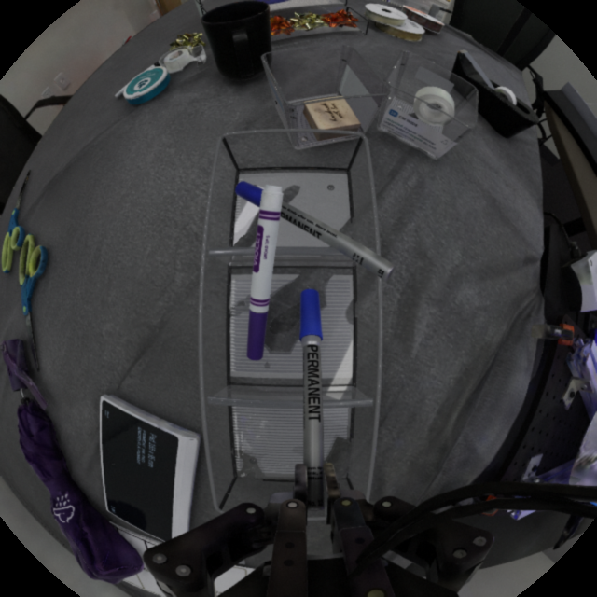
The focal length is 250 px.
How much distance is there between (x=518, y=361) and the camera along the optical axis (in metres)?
0.21

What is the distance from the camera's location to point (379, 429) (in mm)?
217

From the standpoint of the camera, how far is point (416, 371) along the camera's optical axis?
0.22 metres

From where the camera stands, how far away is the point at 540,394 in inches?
8.21

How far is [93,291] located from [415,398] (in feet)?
1.21

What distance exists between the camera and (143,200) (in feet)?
0.78

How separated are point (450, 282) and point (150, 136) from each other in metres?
0.40

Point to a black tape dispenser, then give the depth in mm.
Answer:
(506,112), 207 mm

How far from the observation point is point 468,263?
0.765 feet

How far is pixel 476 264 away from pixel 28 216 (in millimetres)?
665

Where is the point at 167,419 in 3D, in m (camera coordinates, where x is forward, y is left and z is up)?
(0.218, 0.135, -0.124)

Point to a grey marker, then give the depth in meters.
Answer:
(315, 412), 0.148 meters

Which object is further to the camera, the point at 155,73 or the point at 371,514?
the point at 155,73

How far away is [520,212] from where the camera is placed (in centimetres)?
23.9

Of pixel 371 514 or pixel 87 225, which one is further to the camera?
pixel 87 225

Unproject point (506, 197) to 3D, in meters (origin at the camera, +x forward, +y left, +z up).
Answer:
(0.241, -0.277, 0.135)

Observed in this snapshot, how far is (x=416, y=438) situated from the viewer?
217 millimetres

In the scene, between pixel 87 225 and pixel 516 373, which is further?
pixel 87 225

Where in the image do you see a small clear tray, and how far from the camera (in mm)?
(297, 84), 220 mm

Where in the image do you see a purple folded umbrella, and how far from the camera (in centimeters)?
(20,374), 18.7 centimeters

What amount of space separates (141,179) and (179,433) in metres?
0.28
